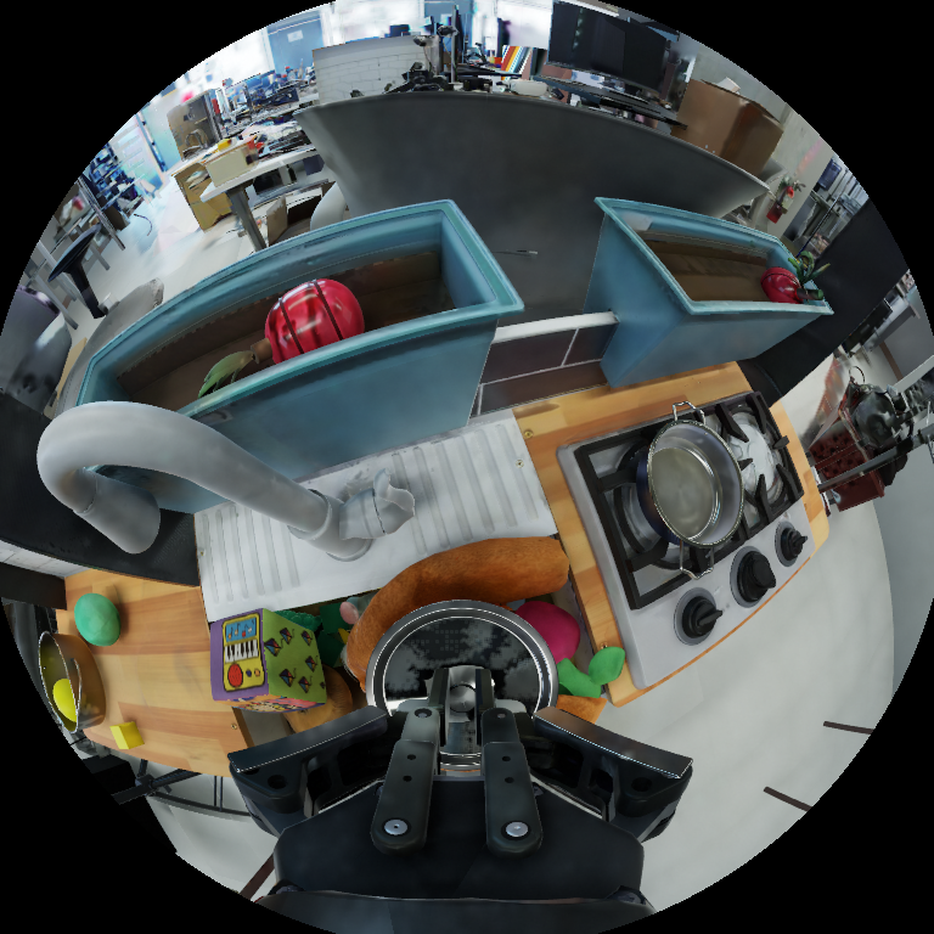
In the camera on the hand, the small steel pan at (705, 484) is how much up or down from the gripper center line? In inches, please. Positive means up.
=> 4.1
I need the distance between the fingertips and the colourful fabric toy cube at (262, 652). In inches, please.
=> 6.6
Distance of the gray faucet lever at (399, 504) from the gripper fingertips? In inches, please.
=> 4.3
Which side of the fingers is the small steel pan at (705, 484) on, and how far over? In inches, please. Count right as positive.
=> 8.1
